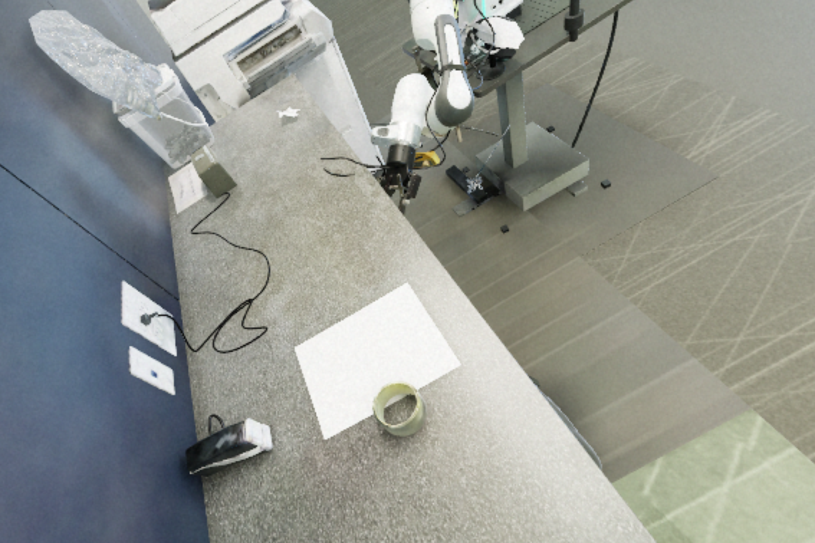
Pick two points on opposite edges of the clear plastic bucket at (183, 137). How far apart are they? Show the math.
Actual span ≈ 21.3 cm
Edges: (148, 144), (195, 107)
Apparent span = sqrt((195 - 148)^2 + (144 - 107)^2) = 60 px
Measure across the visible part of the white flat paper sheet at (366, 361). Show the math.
Actual span ≈ 28.0 cm
Edges: (310, 394), (433, 323)
Apparent span = sqrt((433 - 310)^2 + (394 - 323)^2) = 142 px
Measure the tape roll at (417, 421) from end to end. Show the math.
Actual span ≈ 9.4 cm
Edges: (380, 387), (420, 427)
Apparent span = sqrt((420 - 380)^2 + (427 - 387)^2) = 57 px
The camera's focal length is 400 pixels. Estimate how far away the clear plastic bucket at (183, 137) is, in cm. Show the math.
Distance = focal length * actual span / apparent span = 400 * 21.3 / 60 = 142.0 cm
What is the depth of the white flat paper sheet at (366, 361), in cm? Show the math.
Distance = focal length * actual span / apparent span = 400 * 28.0 / 142 = 78.9 cm
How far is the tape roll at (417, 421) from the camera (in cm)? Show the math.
Distance = focal length * actual span / apparent span = 400 * 9.4 / 57 = 66.0 cm
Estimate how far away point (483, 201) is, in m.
2.049
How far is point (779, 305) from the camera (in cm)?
135.9
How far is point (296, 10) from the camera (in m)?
1.770
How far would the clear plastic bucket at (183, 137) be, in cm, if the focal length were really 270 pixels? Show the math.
Distance = focal length * actual span / apparent span = 270 * 21.3 / 60 = 95.8 cm
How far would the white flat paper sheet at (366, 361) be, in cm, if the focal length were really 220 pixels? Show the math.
Distance = focal length * actual span / apparent span = 220 * 28.0 / 142 = 43.4 cm
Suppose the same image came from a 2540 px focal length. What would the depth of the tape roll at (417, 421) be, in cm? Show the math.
Distance = focal length * actual span / apparent span = 2540 * 9.4 / 57 = 418.9 cm
